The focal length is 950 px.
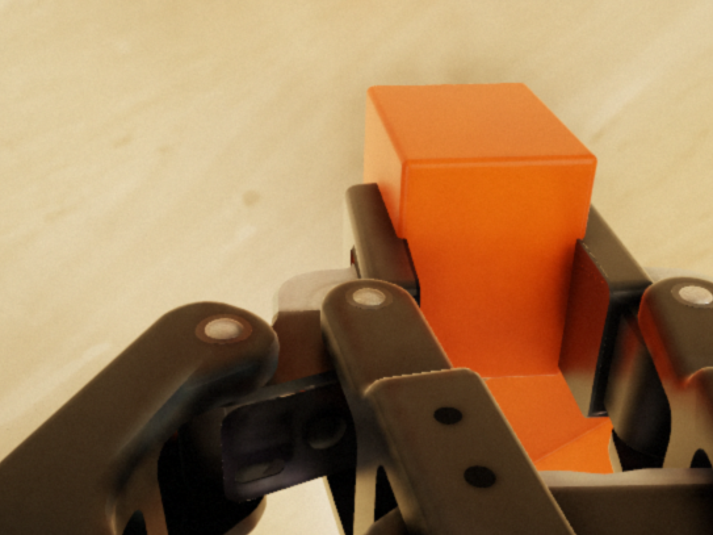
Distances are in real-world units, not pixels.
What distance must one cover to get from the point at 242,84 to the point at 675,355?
10.7 centimetres

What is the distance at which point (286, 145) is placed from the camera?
19.3 cm

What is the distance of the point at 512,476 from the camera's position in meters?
0.081

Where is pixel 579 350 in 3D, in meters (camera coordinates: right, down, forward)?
(0.032, 0.012, 0.140)

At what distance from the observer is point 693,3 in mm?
188

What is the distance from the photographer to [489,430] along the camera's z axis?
0.285 feet

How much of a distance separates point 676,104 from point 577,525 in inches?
5.19

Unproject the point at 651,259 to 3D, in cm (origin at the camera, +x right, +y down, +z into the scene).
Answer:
(6.4, -0.1, 21.3)

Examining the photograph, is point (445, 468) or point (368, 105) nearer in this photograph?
point (445, 468)

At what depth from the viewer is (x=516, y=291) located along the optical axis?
143mm

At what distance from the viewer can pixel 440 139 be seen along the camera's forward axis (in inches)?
5.49

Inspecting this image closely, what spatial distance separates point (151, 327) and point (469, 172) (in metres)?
0.051

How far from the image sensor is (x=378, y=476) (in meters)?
0.094

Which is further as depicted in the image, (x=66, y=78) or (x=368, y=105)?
(x=66, y=78)

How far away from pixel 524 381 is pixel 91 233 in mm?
100

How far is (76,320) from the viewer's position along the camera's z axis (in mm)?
206

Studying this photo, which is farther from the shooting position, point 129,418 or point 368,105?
point 368,105

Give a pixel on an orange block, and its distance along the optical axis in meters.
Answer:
[521,191], 0.136 meters
